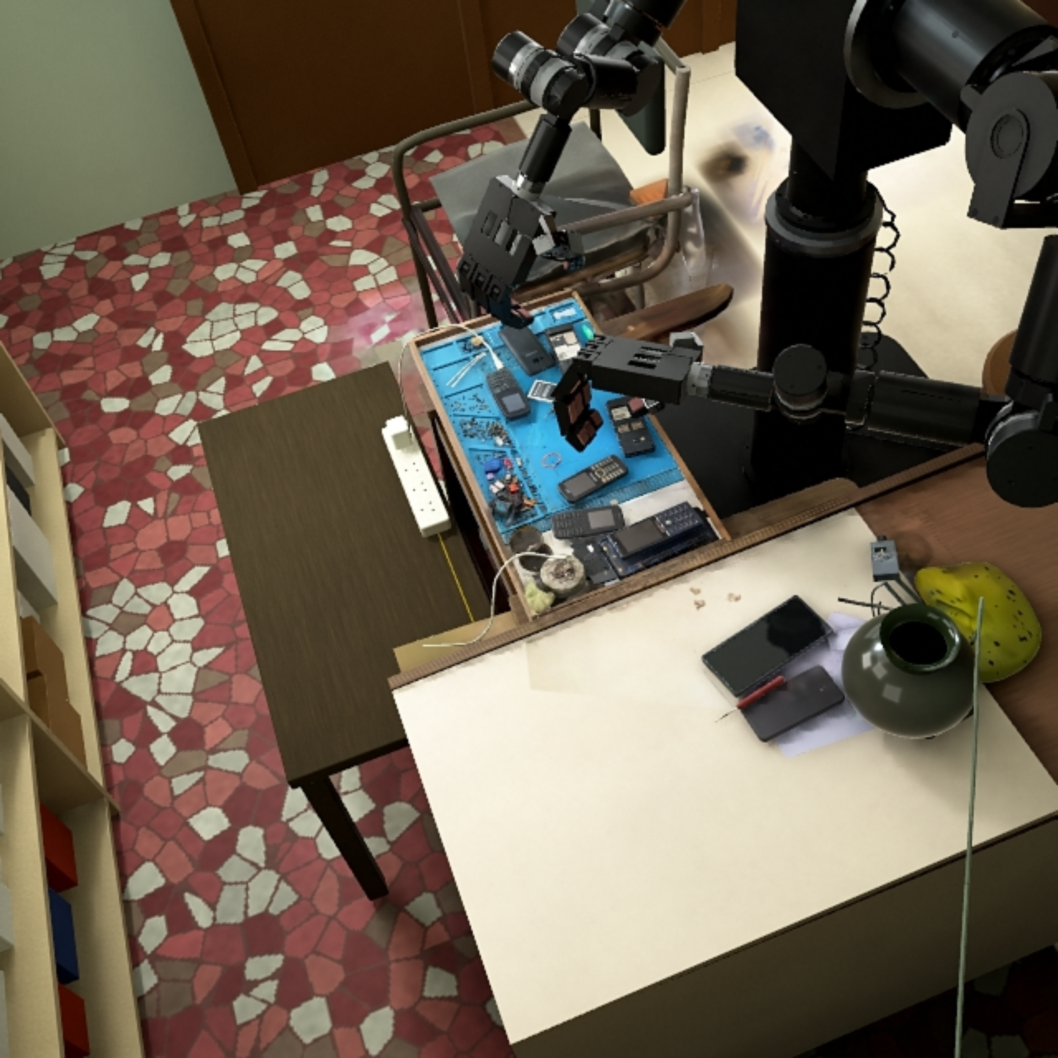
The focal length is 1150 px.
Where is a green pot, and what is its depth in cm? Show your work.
Pixel: (886, 660)
Edges: (908, 603), (908, 736)
Apparent size = 736 - 603 = 133 px
Real size ≈ 16.3 cm
Depth = focal length · real size / apparent size = 1150 · 16.3 / 133 = 140.9 cm
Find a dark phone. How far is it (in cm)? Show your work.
Pixel: (814, 696)
Edges: (749, 725), (834, 681)
Apparent size = √((834 - 749)² + (725 - 681)²) = 96 px
Real size ≈ 13.0 cm
Depth = focal length · real size / apparent size = 1150 · 13.0 / 96 = 155.7 cm
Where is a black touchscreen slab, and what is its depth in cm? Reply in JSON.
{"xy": [746, 671], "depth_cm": 154.9}
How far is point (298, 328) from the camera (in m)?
3.24
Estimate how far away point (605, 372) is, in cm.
160.5
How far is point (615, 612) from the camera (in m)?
1.65
